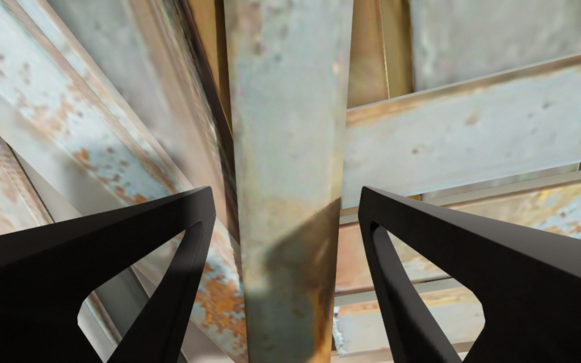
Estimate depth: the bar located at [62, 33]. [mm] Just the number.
92

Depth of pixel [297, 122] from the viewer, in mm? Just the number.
93

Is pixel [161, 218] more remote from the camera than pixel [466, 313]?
no

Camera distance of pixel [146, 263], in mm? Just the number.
121

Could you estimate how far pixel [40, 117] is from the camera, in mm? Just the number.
96

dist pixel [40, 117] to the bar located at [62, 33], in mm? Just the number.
33

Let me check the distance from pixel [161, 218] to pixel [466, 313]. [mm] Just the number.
159

